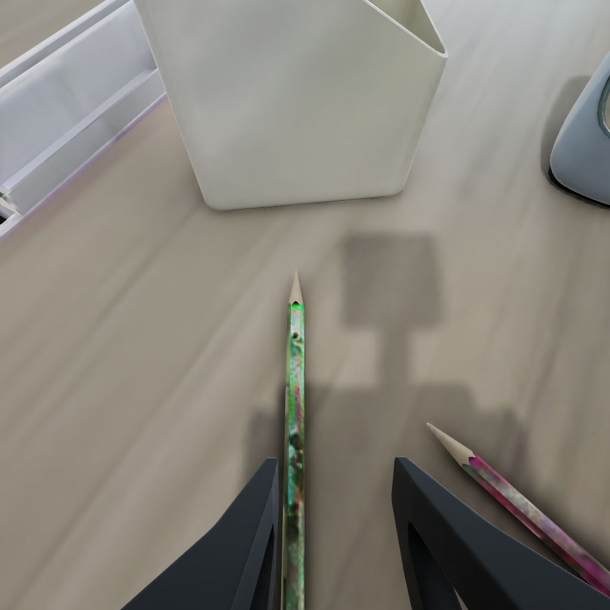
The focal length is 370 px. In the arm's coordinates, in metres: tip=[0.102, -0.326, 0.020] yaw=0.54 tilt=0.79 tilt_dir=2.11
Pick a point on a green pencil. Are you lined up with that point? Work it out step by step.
Green pencil: pixel (294, 408)
Spot straight below the gripper: (326, 482)
Gap right in the picture ≈ -0.012 m
Gap up in the picture ≈ 0.027 m
Picture right, in the arm's axes = (cos(yaw), sin(yaw)) = (cos(0.54), sin(0.54)) = (0.858, 0.514)
Picture up, in the arm's axes = (-sin(yaw), cos(yaw)) = (-0.514, 0.858)
Move = gap right × picture right + gap up × picture up = -0.012 × (0.858, 0.514) + 0.027 × (-0.514, 0.858) = (-0.024, 0.017) m
Goal = tip + move = (0.102, -0.326) + (-0.024, 0.017) = (0.078, -0.309) m
Distance to move = √((-0.024)² + 0.017²) = 0.029 m
Lined up (within 0.02 m)? 0.029 ≥ 0.02, so no
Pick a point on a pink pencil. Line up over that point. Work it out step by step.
Pink pencil: pixel (597, 578)
Spot straight below the gripper: (326, 482)
Gap right in the picture ≈ 0.088 m
Gap up in the picture ≈ -0.028 m
Picture right, in the arm's axes = (cos(yaw), sin(yaw)) = (cos(0.54), sin(0.54)) = (0.858, 0.514)
Picture up, in the arm's axes = (-sin(yaw), cos(yaw)) = (-0.514, 0.858)
Move = gap right × picture right + gap up × picture up = 0.088 × (0.858, 0.514) + (-0.028) × (-0.514, 0.858) = (0.090, 0.021) m
Goal = tip + move = (0.102, -0.326) + (0.090, 0.021) = (0.192, -0.305) m
Distance to move = √(0.090² + 0.021²) = 0.092 m
Lined up to begin with (within 0.02 m)? 0.092 ≥ 0.02, so no
